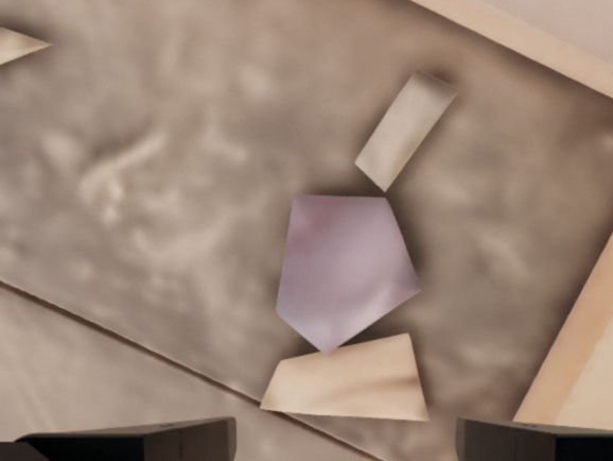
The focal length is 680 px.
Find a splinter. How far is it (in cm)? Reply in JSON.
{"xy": [403, 136], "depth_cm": 21.2}
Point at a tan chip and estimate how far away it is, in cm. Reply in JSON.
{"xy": [346, 392], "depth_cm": 23.0}
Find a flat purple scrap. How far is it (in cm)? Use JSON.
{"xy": [335, 254], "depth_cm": 21.7}
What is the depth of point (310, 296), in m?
0.220
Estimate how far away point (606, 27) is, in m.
0.179
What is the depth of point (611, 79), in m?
0.192
